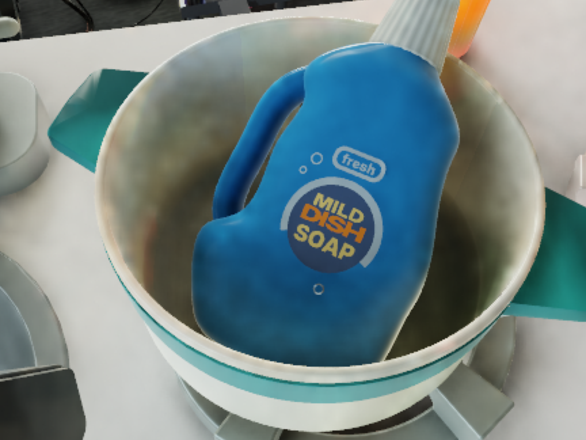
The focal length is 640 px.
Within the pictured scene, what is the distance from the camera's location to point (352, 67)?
7.24 inches

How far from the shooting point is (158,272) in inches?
8.83

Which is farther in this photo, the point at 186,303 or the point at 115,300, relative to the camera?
the point at 115,300

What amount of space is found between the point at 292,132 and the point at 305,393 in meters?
0.075

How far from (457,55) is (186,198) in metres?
0.167

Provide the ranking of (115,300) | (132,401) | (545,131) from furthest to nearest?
(545,131), (115,300), (132,401)

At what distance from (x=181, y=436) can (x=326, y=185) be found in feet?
0.350

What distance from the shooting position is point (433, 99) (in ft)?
0.592

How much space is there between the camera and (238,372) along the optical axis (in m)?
0.152

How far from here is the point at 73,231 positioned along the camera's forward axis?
0.268m

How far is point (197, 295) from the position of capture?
0.189m

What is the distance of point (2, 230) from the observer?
26.7 cm

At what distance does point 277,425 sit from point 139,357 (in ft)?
0.240

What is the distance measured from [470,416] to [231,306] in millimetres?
84

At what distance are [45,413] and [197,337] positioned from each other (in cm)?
7.6

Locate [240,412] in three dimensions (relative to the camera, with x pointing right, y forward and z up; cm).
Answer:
(-1.5, 18.7, -5.6)

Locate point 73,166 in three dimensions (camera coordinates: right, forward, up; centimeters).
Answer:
(-9.8, 28.7, 2.4)

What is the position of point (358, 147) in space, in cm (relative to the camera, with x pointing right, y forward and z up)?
(1.8, 17.9, 2.0)

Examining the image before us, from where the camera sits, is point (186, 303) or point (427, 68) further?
point (186, 303)

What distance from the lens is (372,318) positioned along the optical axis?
17.6cm

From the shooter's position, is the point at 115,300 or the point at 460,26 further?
the point at 460,26

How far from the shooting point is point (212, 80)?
21.9cm

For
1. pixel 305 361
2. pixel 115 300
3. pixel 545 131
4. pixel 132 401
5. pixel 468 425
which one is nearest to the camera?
pixel 305 361
